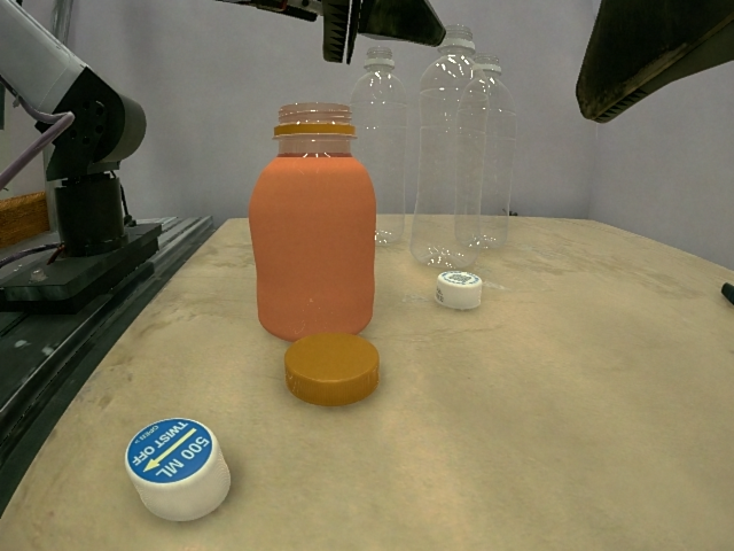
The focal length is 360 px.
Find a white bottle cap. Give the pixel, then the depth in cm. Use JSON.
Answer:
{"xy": [452, 296], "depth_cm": 21.4}

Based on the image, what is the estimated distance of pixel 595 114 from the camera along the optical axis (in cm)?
7.2

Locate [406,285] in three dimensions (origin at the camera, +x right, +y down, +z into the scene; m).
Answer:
(0.028, 0.007, 0.255)

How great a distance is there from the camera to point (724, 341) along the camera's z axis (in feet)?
0.51

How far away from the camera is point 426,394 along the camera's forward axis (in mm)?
137

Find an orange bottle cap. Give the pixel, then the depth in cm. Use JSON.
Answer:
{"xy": [329, 355], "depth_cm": 14.2}

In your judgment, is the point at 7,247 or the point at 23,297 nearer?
the point at 23,297

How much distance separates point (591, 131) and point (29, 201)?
3.499ft

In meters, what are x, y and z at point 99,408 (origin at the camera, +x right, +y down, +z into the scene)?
(-0.109, 0.054, 0.110)

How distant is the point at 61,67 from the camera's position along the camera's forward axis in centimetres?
17.0

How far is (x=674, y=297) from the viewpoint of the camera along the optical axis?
0.23m

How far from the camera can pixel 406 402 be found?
0.13m

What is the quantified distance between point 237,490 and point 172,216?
1.791ft

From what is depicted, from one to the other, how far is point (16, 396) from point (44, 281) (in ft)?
0.32

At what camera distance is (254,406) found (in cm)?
12.5

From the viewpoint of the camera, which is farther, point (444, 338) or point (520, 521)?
point (444, 338)

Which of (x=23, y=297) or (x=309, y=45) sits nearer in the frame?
(x=23, y=297)

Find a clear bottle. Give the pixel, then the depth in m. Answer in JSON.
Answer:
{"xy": [460, 78], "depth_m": 0.234}

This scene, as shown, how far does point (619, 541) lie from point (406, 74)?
2.007 ft

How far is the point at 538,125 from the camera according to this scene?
58.8cm
